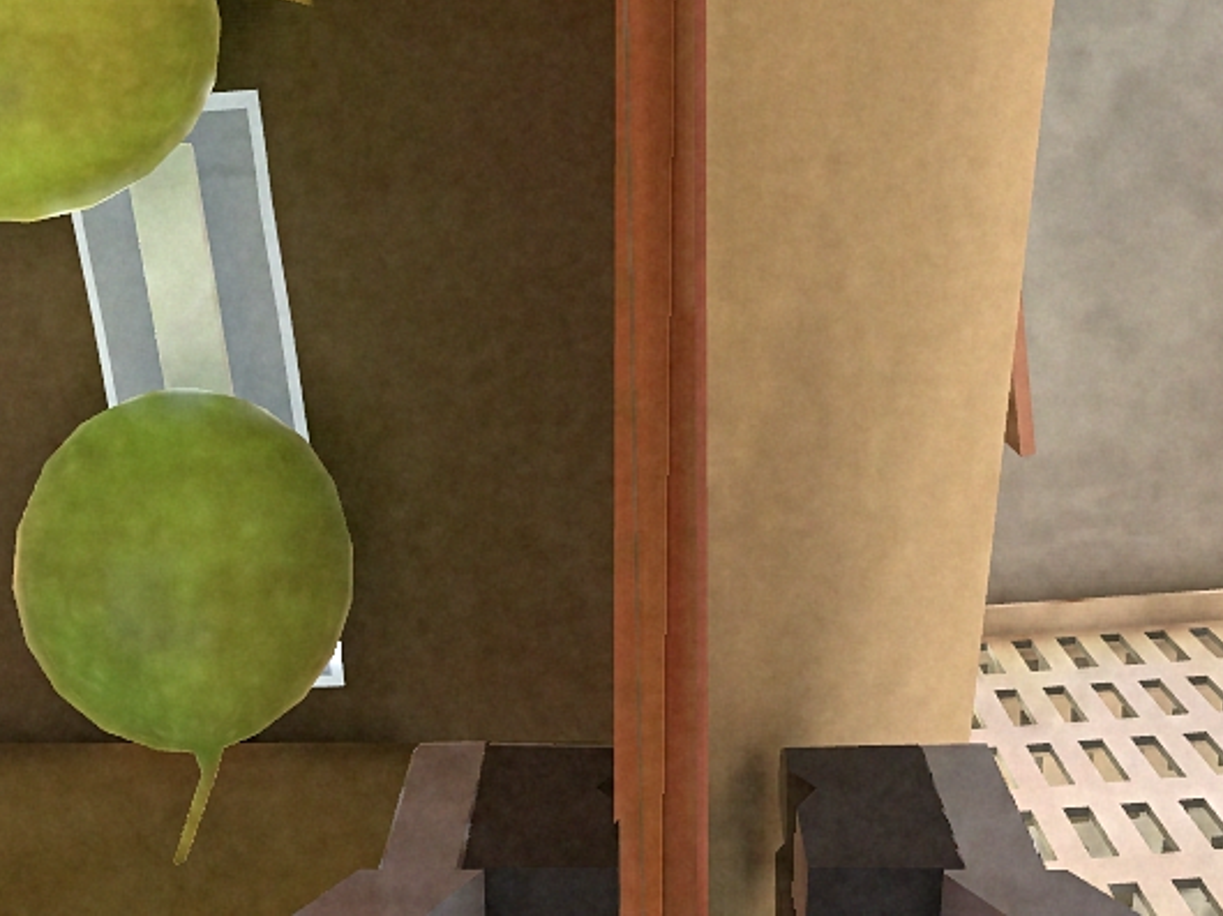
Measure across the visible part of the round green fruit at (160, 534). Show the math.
Real size ≈ 5.7 cm
Opposite edges: (83, 423), (283, 713)
Size in the image = √((283 - 83)² + (713 - 423)²) = 352 px
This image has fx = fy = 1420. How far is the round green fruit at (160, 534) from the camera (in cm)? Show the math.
Distance from the camera = focal length · real size / size in the image = 1420 · 5.7 / 352 = 23.0 cm
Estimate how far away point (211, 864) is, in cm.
25.3
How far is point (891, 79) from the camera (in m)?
0.104
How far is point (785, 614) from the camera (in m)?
0.102
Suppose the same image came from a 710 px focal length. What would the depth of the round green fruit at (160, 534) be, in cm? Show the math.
Distance from the camera = focal length · real size / size in the image = 710 · 5.7 / 352 = 11.5 cm
